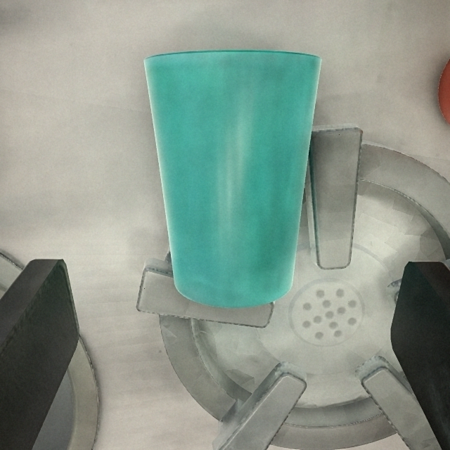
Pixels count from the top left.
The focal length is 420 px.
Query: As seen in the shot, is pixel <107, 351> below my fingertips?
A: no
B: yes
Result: B
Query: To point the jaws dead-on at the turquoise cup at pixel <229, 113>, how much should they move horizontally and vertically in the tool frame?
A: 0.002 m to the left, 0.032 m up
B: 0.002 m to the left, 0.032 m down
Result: A
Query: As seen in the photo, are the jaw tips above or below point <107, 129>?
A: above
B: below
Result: B
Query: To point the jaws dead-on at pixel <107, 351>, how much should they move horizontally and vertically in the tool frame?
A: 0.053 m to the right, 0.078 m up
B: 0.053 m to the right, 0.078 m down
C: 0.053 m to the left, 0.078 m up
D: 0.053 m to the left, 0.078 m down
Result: D
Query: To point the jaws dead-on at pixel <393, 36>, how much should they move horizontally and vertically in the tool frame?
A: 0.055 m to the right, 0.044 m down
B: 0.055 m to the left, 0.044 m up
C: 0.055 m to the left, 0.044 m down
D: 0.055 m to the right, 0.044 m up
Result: D
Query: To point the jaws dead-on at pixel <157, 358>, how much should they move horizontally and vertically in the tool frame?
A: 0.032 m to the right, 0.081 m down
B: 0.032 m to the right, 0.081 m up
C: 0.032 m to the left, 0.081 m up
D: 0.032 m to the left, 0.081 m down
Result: D
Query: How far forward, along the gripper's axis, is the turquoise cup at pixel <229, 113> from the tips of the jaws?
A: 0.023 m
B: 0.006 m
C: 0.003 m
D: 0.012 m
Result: A
